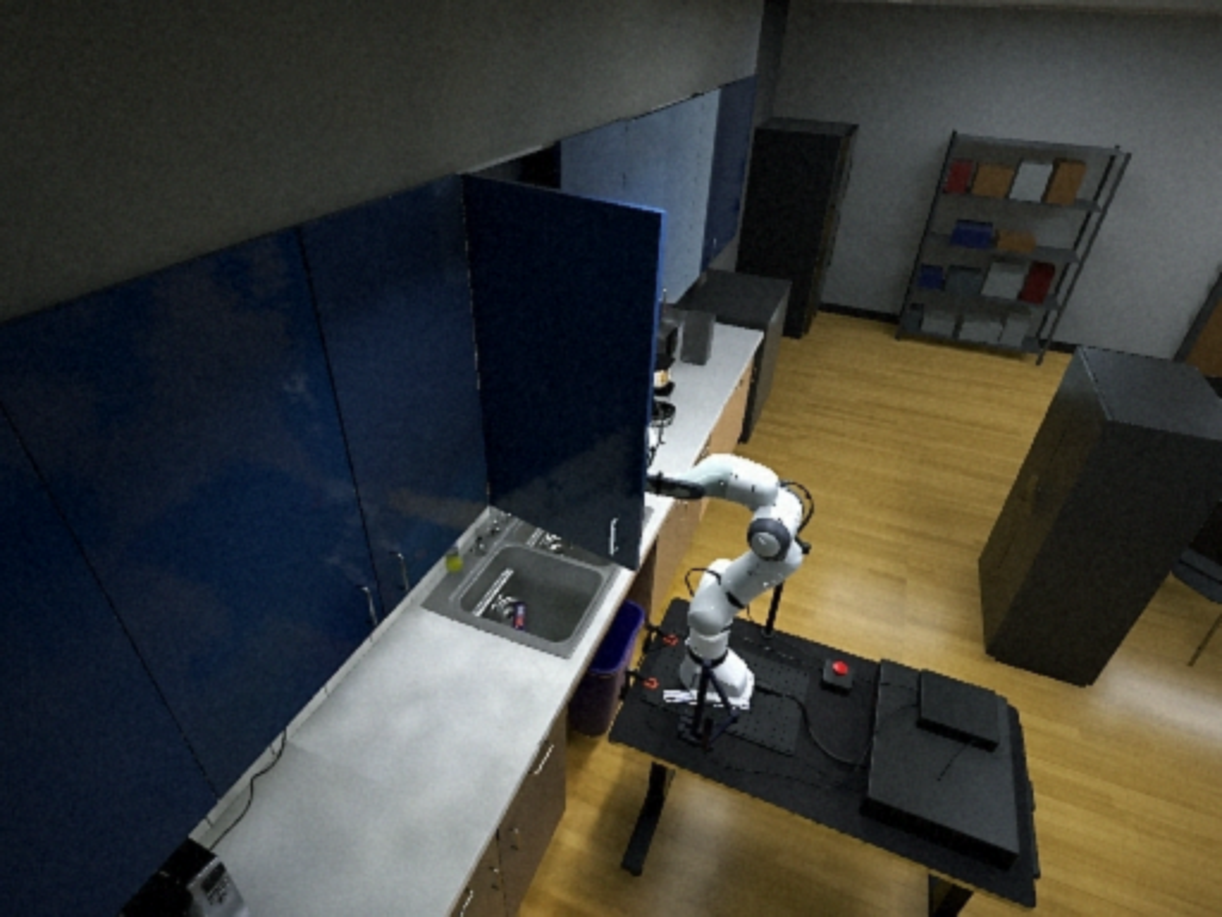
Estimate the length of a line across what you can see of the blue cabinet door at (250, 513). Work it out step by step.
True size ~ 44.3 cm
Opposite edges: (88, 567), (353, 479)
Size in pixels = sqrt((353 - 88)**2 + (567 - 479)**2) = 279 px
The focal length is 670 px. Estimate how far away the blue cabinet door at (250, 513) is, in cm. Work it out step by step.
Depth = focal length * true size / size in pixels = 670 * 44.3 / 279 = 106.4 cm
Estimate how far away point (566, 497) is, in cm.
160.8
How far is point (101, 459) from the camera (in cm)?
80.0
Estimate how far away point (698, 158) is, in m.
2.850
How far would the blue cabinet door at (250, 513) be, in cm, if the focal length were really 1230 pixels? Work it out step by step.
Depth = focal length * true size / size in pixels = 1230 * 44.3 / 279 = 195.3 cm
